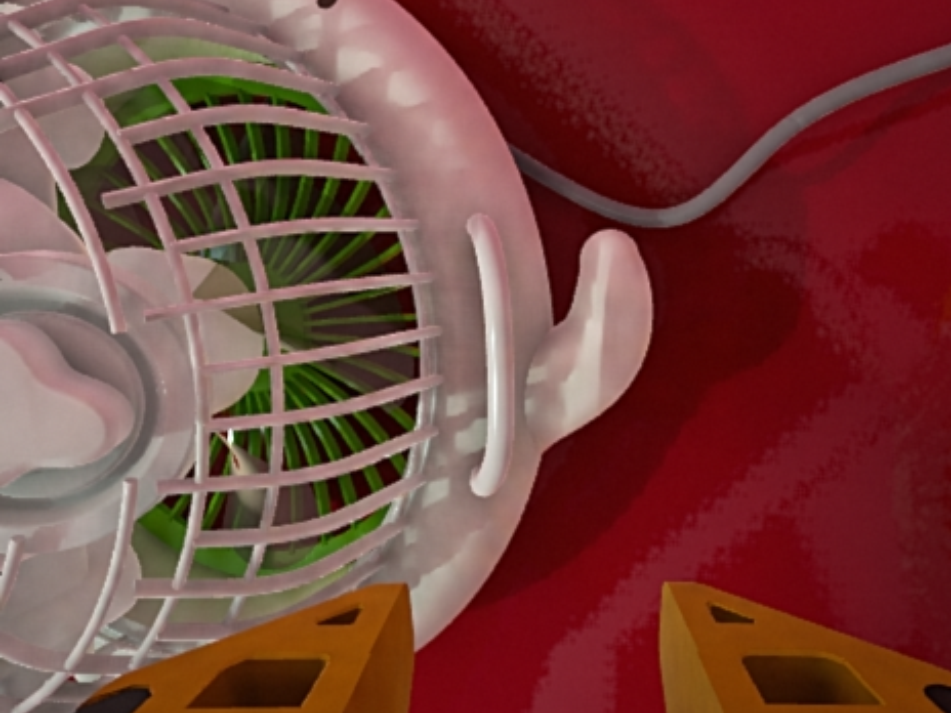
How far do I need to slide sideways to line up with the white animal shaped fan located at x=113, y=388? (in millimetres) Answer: left 77
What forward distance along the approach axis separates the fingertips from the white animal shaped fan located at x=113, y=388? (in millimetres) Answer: 32
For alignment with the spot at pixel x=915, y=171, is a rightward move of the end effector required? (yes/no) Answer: Yes
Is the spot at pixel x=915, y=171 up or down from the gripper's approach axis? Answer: up
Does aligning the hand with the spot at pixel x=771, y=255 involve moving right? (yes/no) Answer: Yes
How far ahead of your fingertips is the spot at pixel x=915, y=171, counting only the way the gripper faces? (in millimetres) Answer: 133
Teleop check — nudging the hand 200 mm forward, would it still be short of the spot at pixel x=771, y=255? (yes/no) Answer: No
